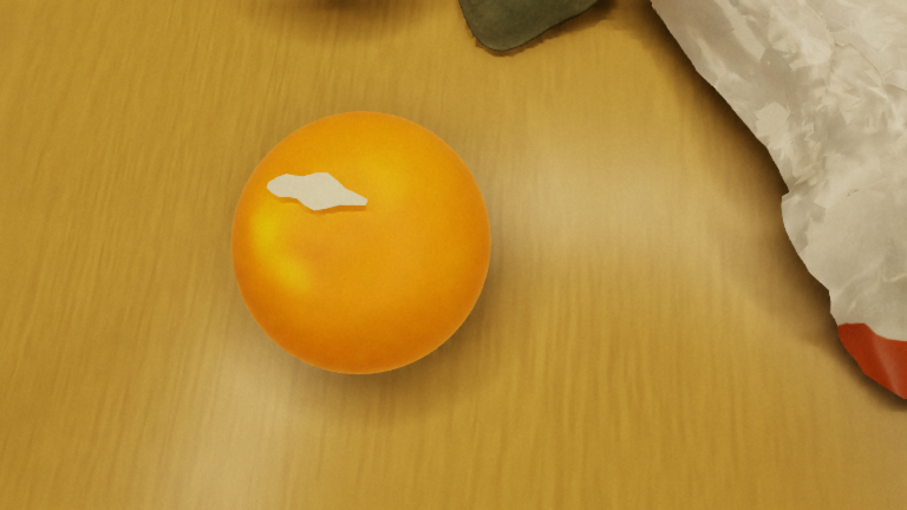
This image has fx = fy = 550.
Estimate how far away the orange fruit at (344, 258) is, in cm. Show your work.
Physical size ≈ 6.8 cm
Endpoints: (268, 335), (453, 150)
Size in pixels = √((453 - 268)² + (335 - 150)²) = 262 px
Depth = focal length · physical size / size in pixels = 550 · 6.8 / 262 = 14.3 cm
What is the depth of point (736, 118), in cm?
19.1
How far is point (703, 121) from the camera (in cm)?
19.3
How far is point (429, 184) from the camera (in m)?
0.14
